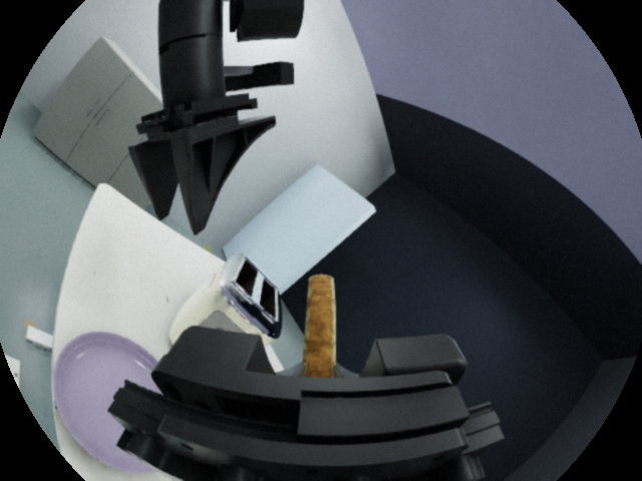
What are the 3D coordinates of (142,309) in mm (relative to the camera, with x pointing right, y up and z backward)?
(-333, -128, -331)

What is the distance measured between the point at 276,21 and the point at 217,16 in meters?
0.049

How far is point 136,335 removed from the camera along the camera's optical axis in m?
0.278

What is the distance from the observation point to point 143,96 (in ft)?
3.276

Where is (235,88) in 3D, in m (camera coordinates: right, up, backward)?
(-0.097, 0.171, -0.210)

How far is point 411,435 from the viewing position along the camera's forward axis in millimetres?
27

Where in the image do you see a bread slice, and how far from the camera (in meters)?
(321, 365), 0.124 meters

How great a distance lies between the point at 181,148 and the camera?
12.1cm

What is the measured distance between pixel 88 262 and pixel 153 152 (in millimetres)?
300

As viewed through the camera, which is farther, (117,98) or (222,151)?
(117,98)

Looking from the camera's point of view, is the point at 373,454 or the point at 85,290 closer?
the point at 373,454

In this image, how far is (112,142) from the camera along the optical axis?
3.398ft

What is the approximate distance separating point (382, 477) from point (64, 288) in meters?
0.425

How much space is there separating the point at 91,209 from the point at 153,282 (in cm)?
22.6

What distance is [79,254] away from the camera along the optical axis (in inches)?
9.77

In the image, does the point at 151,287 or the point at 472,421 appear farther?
the point at 151,287

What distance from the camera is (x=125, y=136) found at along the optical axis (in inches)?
42.49

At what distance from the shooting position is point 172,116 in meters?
0.119
